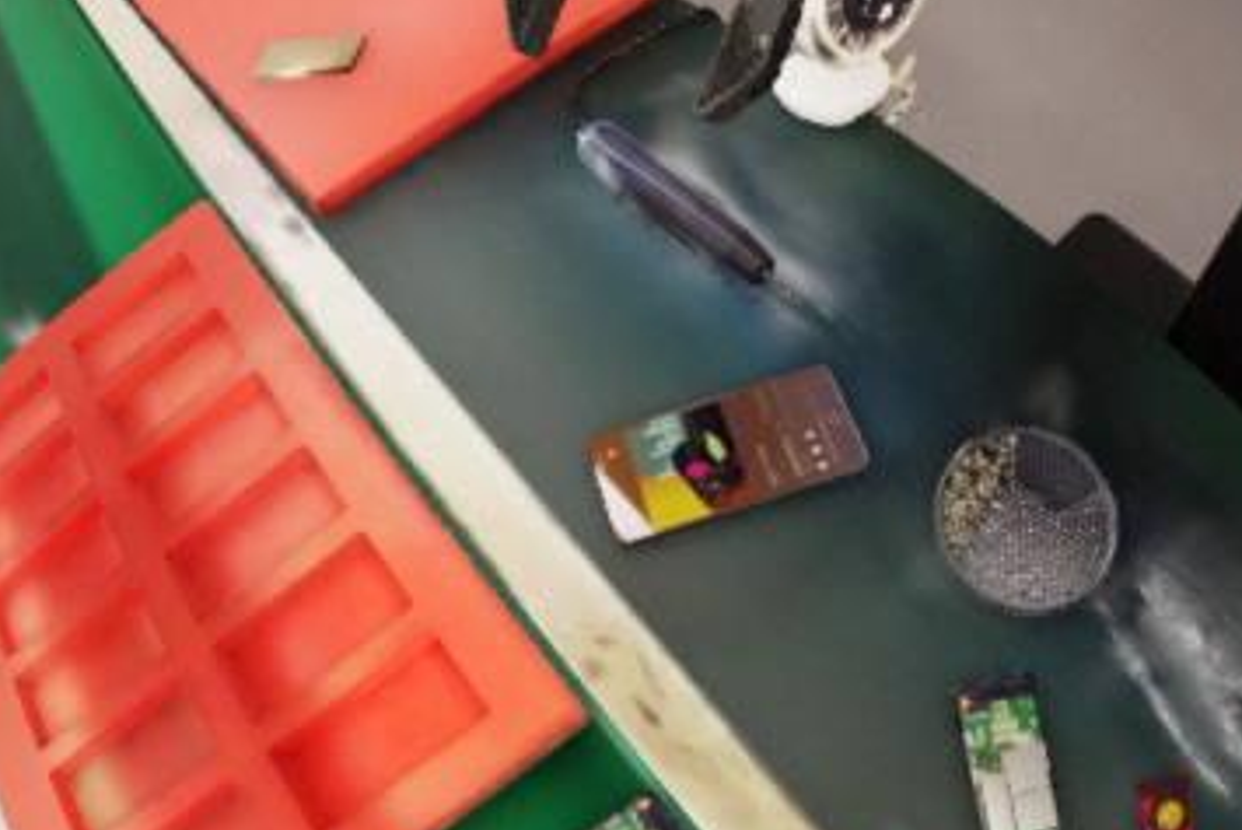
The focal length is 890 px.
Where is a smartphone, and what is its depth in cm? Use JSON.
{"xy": [767, 450], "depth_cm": 52.6}
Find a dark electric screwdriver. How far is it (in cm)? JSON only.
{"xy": [739, 257], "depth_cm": 57.2}
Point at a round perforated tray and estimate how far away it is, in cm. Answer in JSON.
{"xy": [1040, 527], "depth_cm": 46.0}
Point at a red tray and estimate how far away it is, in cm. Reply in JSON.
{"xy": [134, 614], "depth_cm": 60.2}
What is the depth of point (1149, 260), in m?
1.020
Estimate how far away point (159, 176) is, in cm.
83.2
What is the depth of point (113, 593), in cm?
59.1
